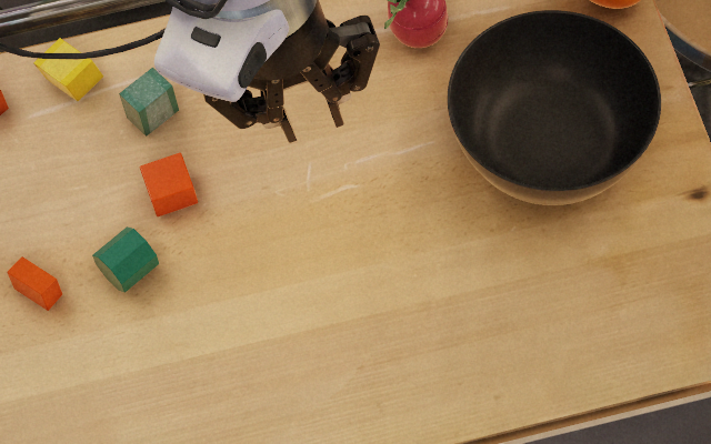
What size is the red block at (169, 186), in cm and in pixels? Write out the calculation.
True size ≈ 4.5 cm
Opposite edges: (160, 158), (177, 210)
Size in the image = √((177 − 160)² + (210 − 158)²) = 55 px
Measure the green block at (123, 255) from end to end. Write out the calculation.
True size ≈ 4.0 cm
Opposite edges: (110, 239), (142, 278)
Size in the image = √((142 − 110)² + (278 − 239)²) = 50 px
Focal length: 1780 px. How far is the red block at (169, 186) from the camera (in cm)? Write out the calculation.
Distance from the camera = focal length × true size / size in the image = 1780 × 4.5 / 55 = 145.6 cm
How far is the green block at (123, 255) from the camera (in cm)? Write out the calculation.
Distance from the camera = focal length × true size / size in the image = 1780 × 4.0 / 50 = 142.4 cm
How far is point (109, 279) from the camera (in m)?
1.424
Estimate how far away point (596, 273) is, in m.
1.414
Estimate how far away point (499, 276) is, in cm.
141.7
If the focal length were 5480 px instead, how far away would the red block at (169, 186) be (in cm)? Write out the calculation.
Distance from the camera = focal length × true size / size in the image = 5480 × 4.5 / 55 = 448.4 cm
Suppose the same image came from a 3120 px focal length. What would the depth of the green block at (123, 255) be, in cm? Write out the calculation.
Distance from the camera = focal length × true size / size in the image = 3120 × 4.0 / 50 = 249.6 cm
